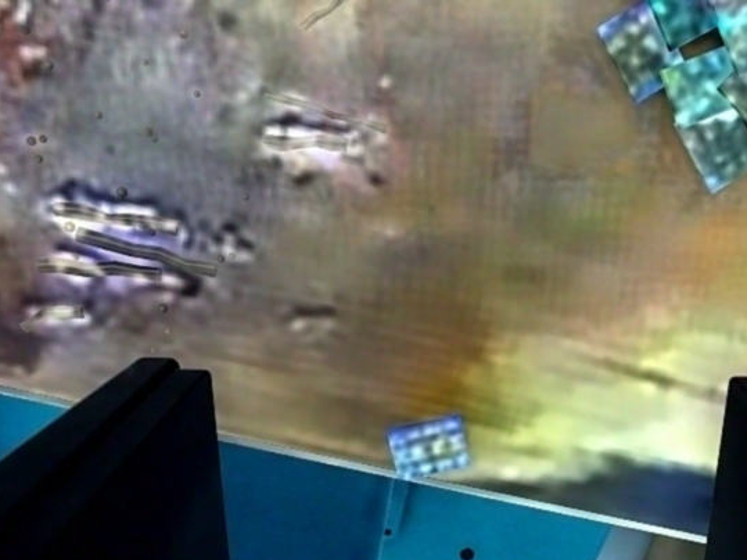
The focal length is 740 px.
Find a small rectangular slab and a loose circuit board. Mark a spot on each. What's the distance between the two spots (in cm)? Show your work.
Small rectangular slab: pixel (435, 448), depth ~ 10.0 cm
Loose circuit board: pixel (726, 146), depth ~ 9.1 cm
Difference across the image ~ 5.3 cm
Depth difference = 10.0 - 9.1 = 0.9 cm
Distance = sqrt(difference across the image**2 + depth difference**2) = sqrt(5.3**2 + 0.9**2) = 5.4 cm
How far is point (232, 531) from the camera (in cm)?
31.5
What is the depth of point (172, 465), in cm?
6.1
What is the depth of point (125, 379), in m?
0.07
